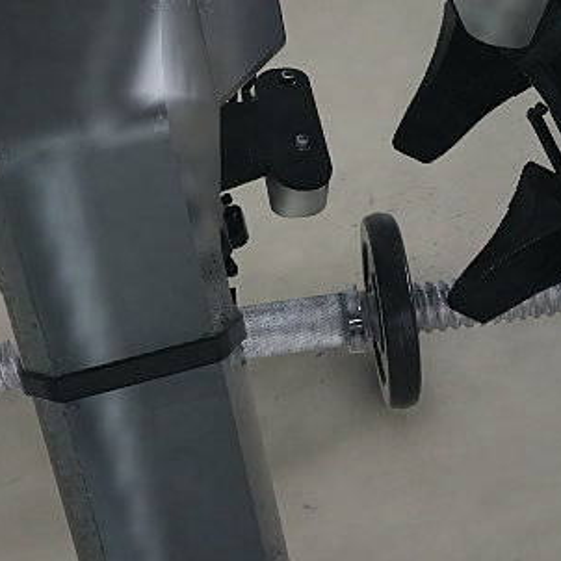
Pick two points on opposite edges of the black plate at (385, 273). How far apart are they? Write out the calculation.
True span ≈ 9.2 cm
Opposite edges: (377, 212), (405, 410)
Apparent span = √((405 - 377)² + (410 - 212)²) = 200 px
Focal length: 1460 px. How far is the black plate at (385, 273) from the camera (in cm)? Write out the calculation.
Depth = focal length × true span / apparent span = 1460 × 9.2 / 200 = 67.2 cm
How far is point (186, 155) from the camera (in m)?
0.255
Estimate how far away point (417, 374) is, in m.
0.650
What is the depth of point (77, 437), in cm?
26.4
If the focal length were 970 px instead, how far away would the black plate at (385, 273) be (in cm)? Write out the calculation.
Depth = focal length × true span / apparent span = 970 × 9.2 / 200 = 44.6 cm
